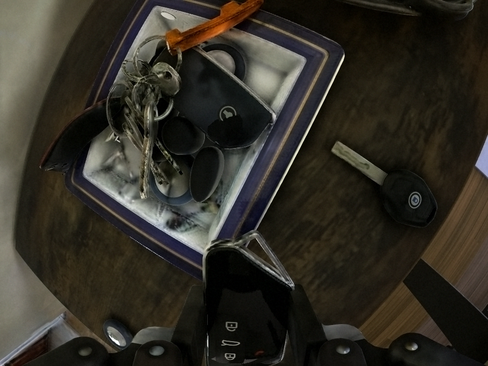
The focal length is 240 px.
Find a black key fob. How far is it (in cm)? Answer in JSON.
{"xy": [177, 127], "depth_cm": 12.5}
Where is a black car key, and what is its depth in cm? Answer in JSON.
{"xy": [418, 208], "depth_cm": 13.0}
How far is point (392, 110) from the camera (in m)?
0.14
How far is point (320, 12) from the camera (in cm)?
13.4
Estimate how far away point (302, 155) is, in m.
0.15
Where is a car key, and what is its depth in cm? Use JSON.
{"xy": [217, 97], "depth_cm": 11.8}
